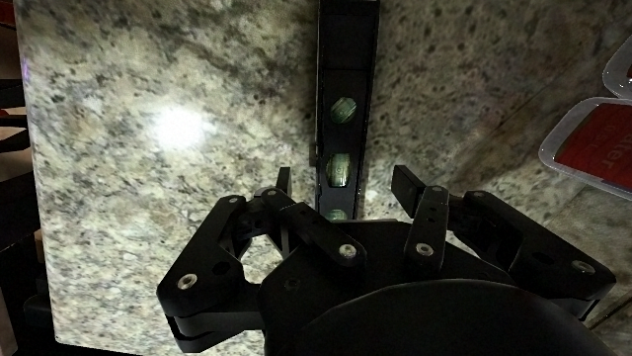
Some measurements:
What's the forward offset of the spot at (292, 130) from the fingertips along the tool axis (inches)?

1.0 in

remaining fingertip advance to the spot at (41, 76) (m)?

0.025 m

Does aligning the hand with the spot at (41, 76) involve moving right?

no

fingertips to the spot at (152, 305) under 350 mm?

yes

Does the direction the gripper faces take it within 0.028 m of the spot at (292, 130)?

no

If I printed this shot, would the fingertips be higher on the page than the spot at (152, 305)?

yes

